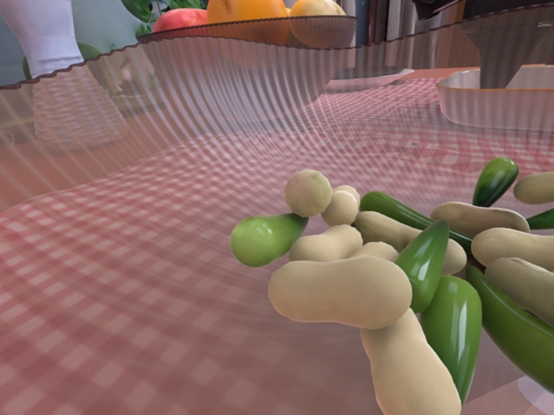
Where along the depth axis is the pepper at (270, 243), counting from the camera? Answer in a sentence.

From the lens, the pepper at (270, 243) is about 3.2 inches away.

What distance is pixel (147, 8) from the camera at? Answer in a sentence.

The distance from the camera to pixel (147, 8) is 15.7 inches.

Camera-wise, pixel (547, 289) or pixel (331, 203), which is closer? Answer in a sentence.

The nearer to the camera, of pixel (547, 289) and pixel (331, 203), is pixel (547, 289).

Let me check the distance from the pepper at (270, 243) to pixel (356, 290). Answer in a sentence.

As the crow flies, the pepper at (270, 243) to pixel (356, 290) is 1.1 inches.

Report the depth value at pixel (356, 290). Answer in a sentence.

The camera is separated from pixel (356, 290) by 2.4 inches.

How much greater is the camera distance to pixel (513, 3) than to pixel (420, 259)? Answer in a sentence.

Along the depth axis, pixel (513, 3) lies beyond pixel (420, 259) by 4.8 inches.

